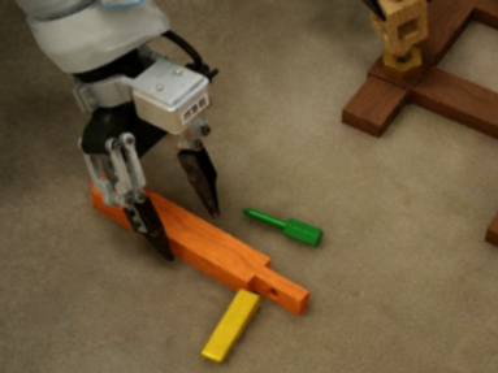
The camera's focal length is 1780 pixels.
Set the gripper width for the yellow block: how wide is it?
0.02m.

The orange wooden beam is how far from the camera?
1.35m.

